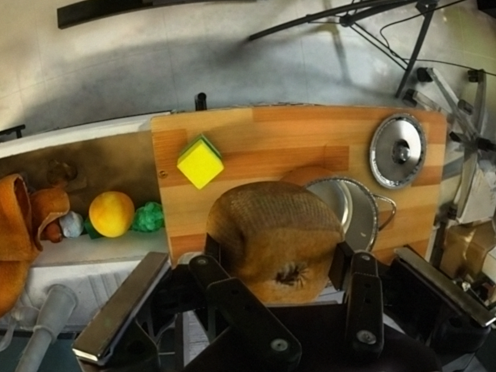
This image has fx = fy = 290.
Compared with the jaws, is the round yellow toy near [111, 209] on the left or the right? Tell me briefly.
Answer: Hmm, left.
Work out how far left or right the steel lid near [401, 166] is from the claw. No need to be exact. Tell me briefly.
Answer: Roughly 8 in to the right.
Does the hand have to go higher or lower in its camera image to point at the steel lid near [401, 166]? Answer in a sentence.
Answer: It's up.
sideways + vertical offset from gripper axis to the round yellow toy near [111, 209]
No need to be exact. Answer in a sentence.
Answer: In the tool frame, pointing the fingers straight at the round yellow toy near [111, 209] calls for a shift of 7 in to the left and 2 in down.
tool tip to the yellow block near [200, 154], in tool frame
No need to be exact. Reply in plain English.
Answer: About 2 in to the left, 1 in up and 4 in forward.
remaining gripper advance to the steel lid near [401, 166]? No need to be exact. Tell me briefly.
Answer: 7 in along the approach axis.
